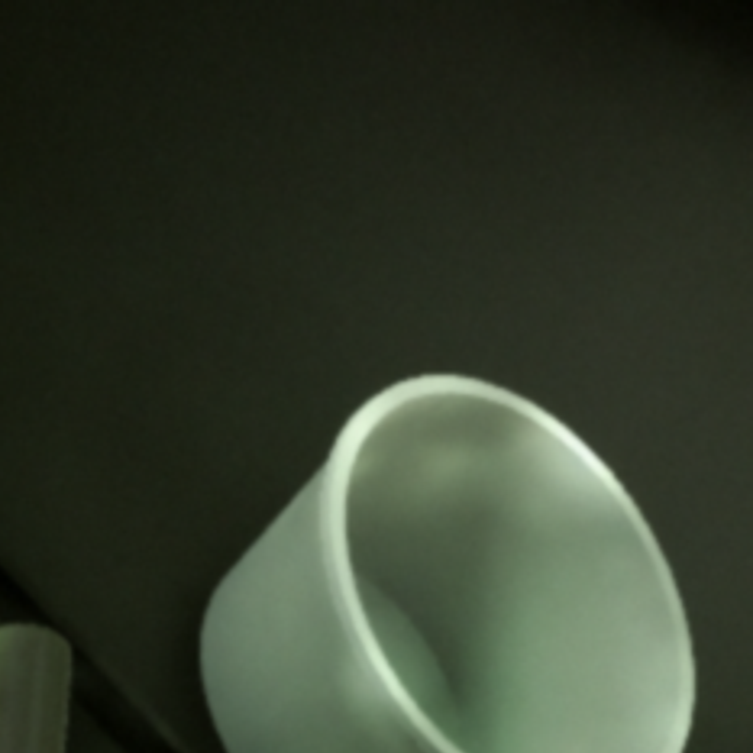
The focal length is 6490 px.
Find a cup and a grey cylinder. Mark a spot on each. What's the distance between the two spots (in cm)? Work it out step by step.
Cup: pixel (431, 544), depth ~ 89.4 cm
Grey cylinder: pixel (30, 664), depth ~ 83.1 cm
Gap in the image plane ~ 5.5 cm
Depth gap = 89.4 - 83.1 = 6.3 cm
Distance = sqrt(gap in the image plane**2 + depth gap**2) = sqrt(5.5**2 + 6.3**2) = 8.4 cm
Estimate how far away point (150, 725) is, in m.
0.847
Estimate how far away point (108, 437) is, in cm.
88.0
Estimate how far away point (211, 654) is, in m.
0.871
